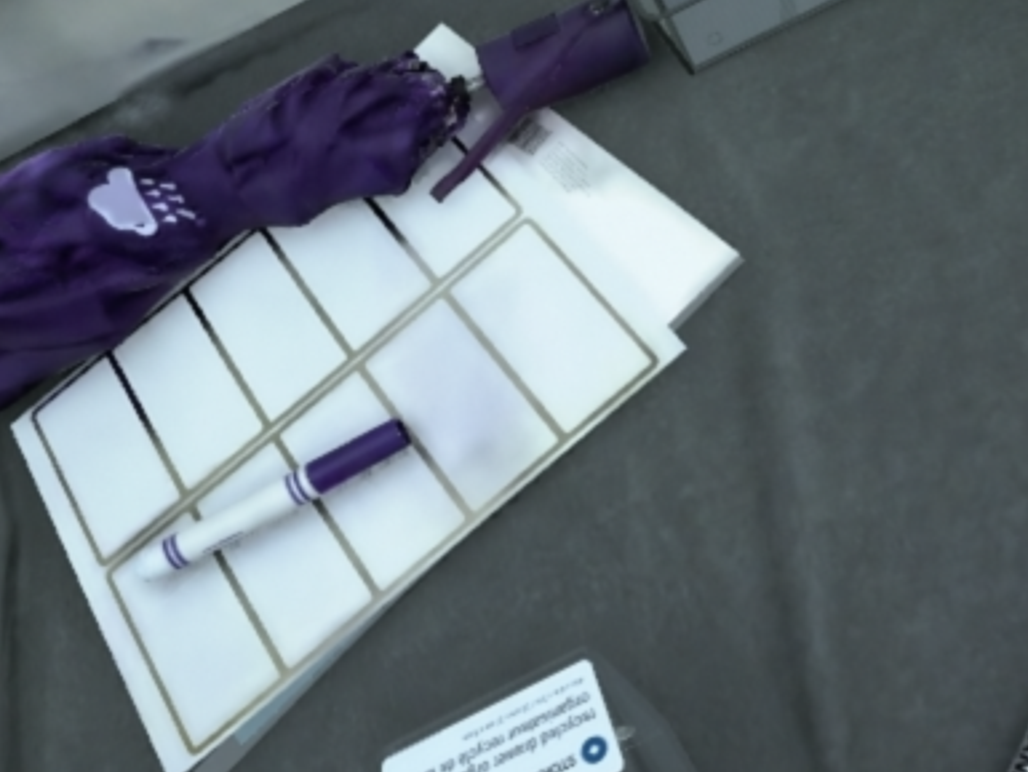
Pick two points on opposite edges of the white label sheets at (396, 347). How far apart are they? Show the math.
True span ≈ 28.0 cm
Endpoints: (91, 605), (561, 208)
Span in the image = √((561 - 91)² + (605 - 208)²) = 615 px
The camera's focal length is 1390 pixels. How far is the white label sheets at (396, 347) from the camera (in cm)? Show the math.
Depth = focal length · true span / span in the image = 1390 · 28.0 / 615 = 63.3 cm
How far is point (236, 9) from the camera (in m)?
0.767
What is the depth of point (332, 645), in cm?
57.3
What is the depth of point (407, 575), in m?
0.574
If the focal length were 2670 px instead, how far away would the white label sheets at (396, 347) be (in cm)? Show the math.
Depth = focal length · true span / span in the image = 2670 · 28.0 / 615 = 121.6 cm
